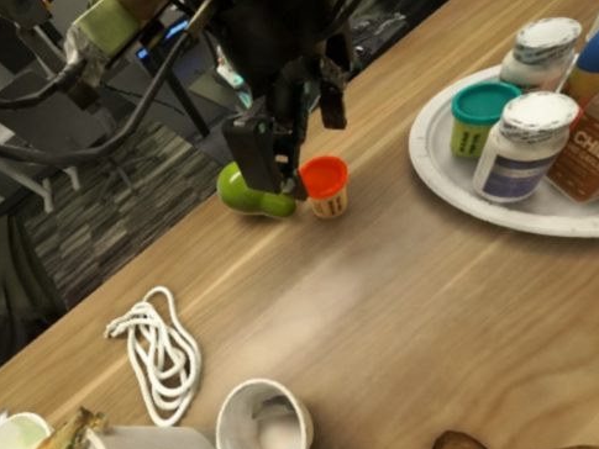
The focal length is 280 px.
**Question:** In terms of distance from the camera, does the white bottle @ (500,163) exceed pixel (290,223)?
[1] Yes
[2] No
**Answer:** [2] No

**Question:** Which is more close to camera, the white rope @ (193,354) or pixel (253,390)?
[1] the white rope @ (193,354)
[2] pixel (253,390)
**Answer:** [2] pixel (253,390)

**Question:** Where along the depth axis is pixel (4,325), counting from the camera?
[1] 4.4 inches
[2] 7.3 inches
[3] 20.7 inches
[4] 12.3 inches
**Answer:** [3] 20.7 inches

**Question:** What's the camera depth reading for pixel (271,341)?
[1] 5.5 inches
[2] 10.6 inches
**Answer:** [2] 10.6 inches

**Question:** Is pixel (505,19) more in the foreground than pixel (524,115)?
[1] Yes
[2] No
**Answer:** [2] No

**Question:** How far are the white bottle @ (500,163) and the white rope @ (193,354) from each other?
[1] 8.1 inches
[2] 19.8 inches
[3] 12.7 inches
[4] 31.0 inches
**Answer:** [3] 12.7 inches

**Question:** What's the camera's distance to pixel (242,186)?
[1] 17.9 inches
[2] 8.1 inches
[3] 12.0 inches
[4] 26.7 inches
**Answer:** [3] 12.0 inches

